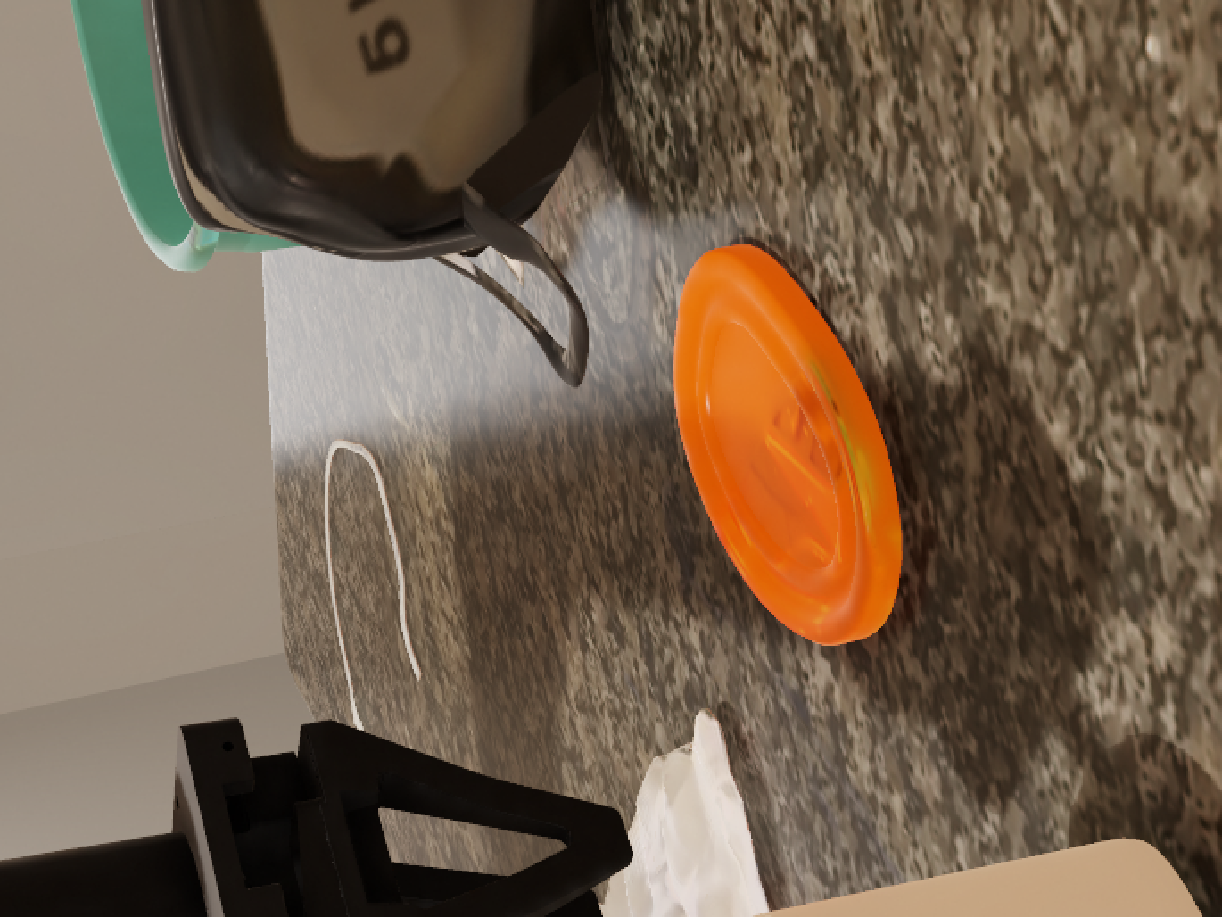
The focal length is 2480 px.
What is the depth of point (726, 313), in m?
0.733
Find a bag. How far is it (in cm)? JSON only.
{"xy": [379, 161], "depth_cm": 77.5}
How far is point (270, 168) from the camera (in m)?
0.761
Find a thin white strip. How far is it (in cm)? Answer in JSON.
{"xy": [341, 443], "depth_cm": 119.4}
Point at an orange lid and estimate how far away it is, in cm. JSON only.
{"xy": [769, 454], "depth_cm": 72.9}
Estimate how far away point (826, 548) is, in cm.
70.6
